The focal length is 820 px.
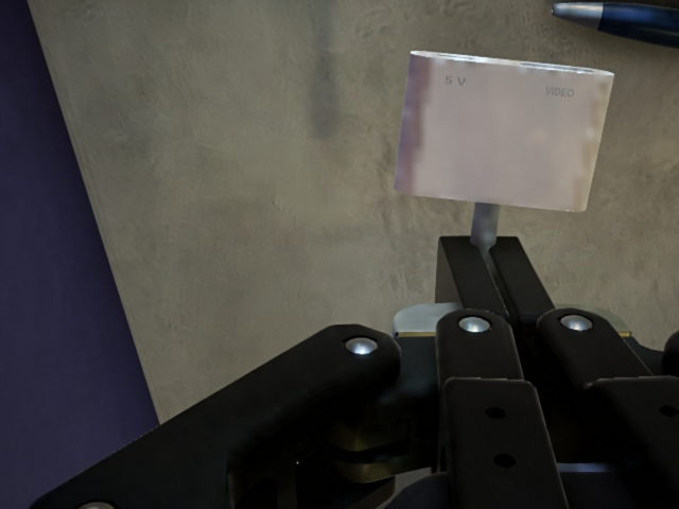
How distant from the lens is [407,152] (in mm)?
153

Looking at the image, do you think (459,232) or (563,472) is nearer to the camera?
(563,472)

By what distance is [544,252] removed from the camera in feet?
0.951

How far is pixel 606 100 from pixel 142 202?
7.88 inches

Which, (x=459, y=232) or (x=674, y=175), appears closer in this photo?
(x=674, y=175)

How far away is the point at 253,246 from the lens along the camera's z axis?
308 mm

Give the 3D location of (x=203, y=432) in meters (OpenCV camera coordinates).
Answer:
(-0.017, 0.022, 0.100)

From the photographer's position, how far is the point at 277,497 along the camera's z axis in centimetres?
10.7

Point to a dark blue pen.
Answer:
(647,24)

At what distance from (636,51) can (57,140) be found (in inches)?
8.58

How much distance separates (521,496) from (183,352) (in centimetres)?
27.0

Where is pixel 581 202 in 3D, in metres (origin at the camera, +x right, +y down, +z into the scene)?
(0.046, -0.010, 0.155)

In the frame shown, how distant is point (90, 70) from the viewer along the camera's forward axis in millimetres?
284

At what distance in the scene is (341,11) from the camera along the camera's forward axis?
260 millimetres

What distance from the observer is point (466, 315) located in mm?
128

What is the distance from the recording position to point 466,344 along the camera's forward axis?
0.120 metres

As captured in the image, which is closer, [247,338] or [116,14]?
[116,14]

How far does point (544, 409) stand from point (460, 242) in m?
0.045

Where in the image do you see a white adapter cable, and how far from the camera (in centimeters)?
[492, 108], 14.9 centimeters
